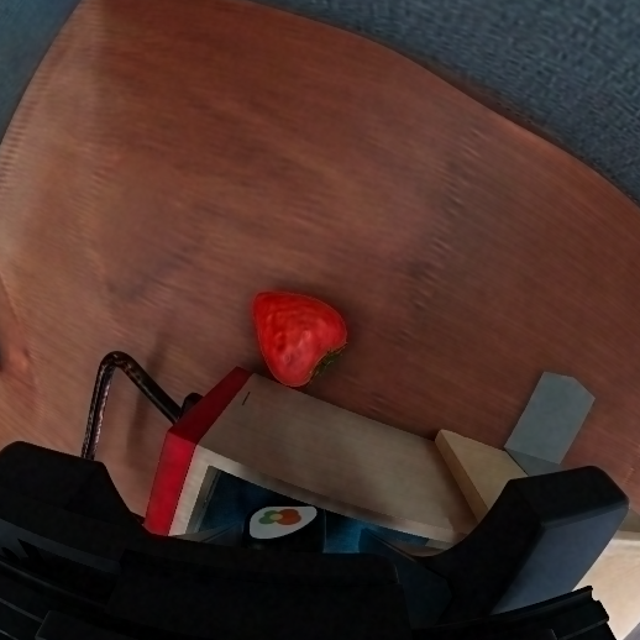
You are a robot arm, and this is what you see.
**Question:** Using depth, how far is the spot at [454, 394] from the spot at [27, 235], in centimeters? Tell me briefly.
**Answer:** They're about 28.8 cm apart.

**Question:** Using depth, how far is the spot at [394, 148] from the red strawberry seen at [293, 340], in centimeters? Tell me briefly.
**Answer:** They're about 11.4 cm apart.

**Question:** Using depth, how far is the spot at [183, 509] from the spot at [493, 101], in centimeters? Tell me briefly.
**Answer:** They're about 25.8 cm apart.

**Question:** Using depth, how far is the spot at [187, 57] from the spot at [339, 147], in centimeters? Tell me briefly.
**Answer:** They're about 11.3 cm apart.

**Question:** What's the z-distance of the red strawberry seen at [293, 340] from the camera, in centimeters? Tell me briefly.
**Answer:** Roughly 15.2 cm.

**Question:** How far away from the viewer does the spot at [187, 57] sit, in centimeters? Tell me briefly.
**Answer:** The depth is 17.4 cm.

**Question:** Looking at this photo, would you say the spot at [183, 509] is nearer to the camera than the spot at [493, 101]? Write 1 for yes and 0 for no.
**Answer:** 1

